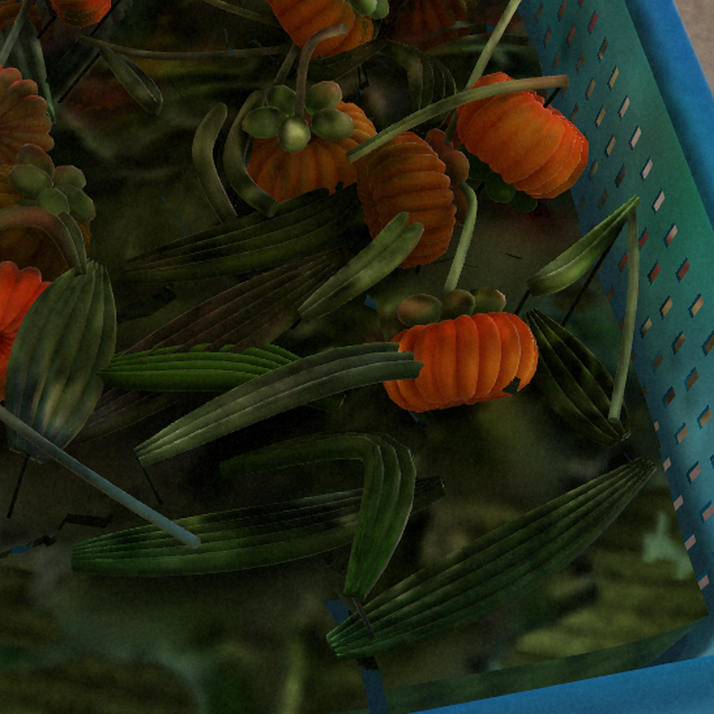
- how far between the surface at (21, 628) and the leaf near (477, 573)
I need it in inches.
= 3.9
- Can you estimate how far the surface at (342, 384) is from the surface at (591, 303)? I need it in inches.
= 2.9
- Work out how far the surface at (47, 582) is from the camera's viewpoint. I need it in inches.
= 10.1
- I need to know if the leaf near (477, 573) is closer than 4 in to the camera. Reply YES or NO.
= NO.
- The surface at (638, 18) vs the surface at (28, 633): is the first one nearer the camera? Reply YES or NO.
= NO.
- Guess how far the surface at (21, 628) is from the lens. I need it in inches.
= 9.8
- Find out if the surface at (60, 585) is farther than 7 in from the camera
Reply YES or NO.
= YES.
